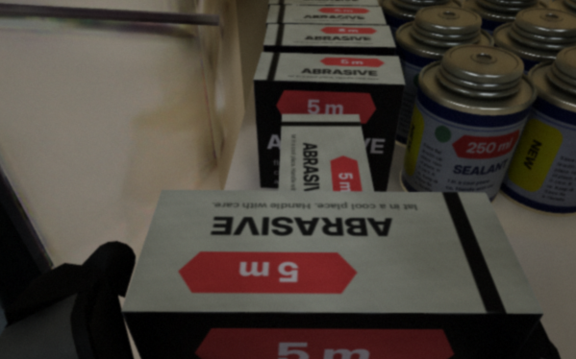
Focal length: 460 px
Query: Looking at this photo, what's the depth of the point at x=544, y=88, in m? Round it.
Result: Approx. 0.27 m.
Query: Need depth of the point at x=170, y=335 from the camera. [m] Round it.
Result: Approx. 0.10 m.
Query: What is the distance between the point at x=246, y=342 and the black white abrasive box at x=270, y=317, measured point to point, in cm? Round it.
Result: Approx. 1 cm.
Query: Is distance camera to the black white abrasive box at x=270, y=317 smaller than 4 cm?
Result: No.
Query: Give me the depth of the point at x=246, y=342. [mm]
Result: Approx. 99 mm.
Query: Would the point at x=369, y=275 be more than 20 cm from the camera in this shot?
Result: No.
